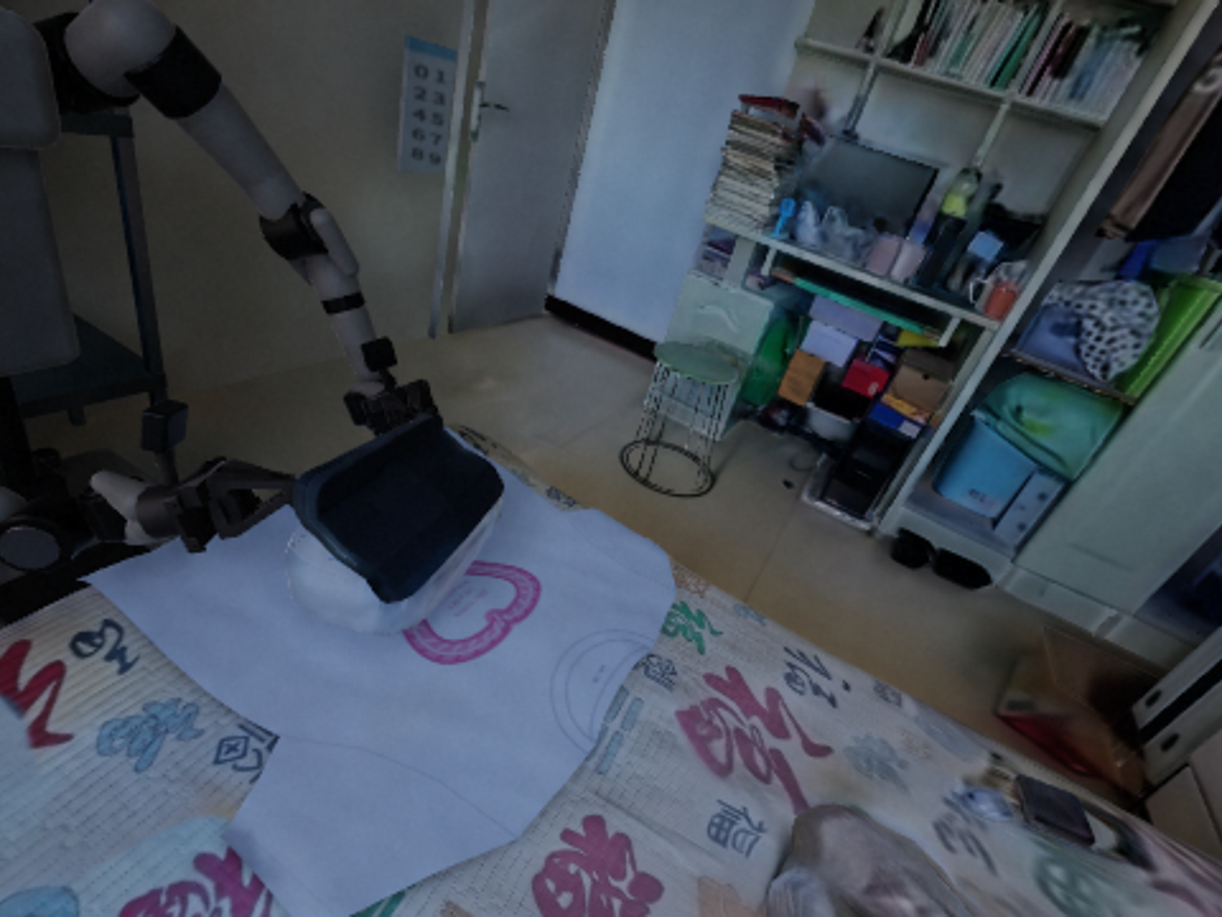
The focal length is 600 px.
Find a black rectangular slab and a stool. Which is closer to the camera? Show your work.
Black rectangular slab: pixel (370, 518), depth ≈ 65.8 cm
Stool: pixel (714, 365), depth ≈ 184.3 cm
Comparison: 65.8 < 184.3
Closer: black rectangular slab
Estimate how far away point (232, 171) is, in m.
0.80
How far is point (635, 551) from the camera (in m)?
1.02
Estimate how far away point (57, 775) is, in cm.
52.5
